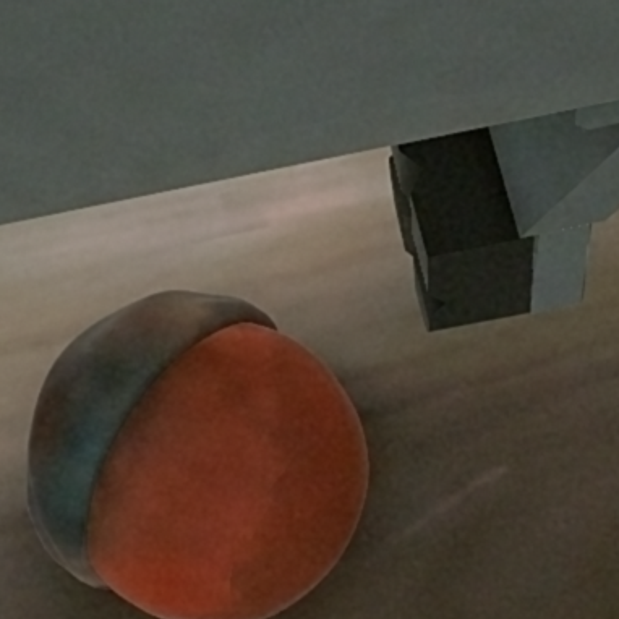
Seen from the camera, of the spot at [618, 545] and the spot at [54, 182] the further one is the spot at [618, 545].
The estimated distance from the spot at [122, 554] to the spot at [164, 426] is 2cm.
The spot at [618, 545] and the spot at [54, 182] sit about 16cm from each other.
